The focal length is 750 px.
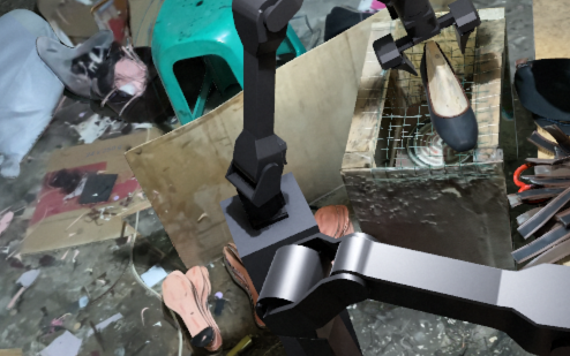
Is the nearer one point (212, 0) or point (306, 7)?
point (212, 0)

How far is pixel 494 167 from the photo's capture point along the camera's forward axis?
1316 mm

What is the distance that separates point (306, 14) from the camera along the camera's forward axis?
2527 millimetres

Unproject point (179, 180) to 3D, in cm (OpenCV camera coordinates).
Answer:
(-23.2, 0.5, 165.9)

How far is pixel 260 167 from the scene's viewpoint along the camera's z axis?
1182 millimetres

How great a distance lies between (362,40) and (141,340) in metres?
0.90

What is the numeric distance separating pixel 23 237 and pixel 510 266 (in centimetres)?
139.5

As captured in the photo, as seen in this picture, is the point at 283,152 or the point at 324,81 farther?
the point at 324,81

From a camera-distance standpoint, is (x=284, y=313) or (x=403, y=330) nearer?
(x=284, y=313)

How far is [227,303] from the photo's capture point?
184.8 centimetres

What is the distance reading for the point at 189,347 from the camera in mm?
1796

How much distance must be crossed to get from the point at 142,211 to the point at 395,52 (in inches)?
42.82

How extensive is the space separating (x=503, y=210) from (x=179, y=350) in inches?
32.94

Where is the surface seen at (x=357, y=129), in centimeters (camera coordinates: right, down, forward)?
(14.0, -9.4, 144.8)

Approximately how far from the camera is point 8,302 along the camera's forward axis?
6.768 ft

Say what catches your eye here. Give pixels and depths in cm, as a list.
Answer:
- black shoe [440, 78]: 135.1 cm

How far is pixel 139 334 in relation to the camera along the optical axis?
6.112 ft

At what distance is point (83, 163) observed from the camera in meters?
2.35
